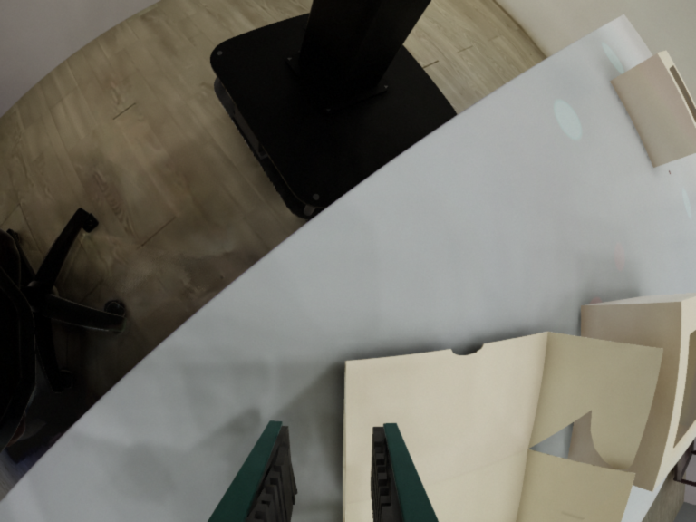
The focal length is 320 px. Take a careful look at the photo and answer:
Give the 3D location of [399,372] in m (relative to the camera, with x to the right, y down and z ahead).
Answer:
(0.022, 0.048, 0.134)

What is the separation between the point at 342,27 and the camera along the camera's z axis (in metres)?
0.427

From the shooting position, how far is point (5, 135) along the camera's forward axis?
69.2cm

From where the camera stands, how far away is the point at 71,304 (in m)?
0.657

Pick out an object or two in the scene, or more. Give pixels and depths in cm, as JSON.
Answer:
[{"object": "cream window box", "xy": [658, 120], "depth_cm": 22.7}, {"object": "black office chair", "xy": [28, 295], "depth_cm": 55.3}]

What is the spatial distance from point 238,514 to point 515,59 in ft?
6.651

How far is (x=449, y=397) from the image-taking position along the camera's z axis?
5.58 inches

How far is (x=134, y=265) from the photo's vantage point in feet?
2.719

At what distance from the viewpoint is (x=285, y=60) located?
0.615 meters

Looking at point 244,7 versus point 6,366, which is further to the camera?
point 244,7

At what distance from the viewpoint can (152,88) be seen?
88.9cm

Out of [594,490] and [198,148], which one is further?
[198,148]

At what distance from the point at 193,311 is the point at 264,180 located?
45.2cm

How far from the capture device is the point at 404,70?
0.694 m

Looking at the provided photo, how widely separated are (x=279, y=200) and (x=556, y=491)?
96.0cm

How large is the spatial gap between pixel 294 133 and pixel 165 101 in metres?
0.672

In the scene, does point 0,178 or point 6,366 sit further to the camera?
point 0,178

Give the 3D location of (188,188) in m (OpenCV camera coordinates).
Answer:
(-0.491, -0.225, 0.898)
